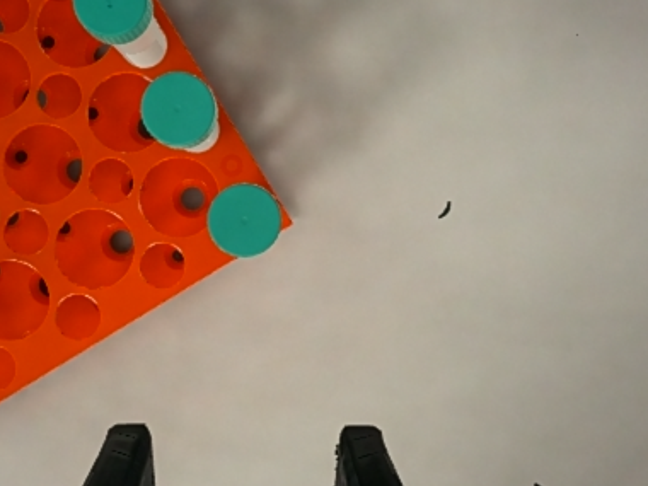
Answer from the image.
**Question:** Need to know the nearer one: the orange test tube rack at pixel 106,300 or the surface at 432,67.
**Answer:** The orange test tube rack at pixel 106,300.

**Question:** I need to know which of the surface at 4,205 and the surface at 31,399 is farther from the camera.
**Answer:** The surface at 31,399.

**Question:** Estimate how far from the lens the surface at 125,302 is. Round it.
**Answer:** 0.26 metres.

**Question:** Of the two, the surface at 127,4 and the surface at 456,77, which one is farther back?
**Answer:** The surface at 456,77.

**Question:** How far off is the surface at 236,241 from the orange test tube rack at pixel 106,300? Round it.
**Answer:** 0.08 metres.

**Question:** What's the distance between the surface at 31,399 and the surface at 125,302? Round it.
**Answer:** 0.09 metres.

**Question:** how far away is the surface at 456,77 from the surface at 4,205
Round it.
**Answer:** 0.20 metres.

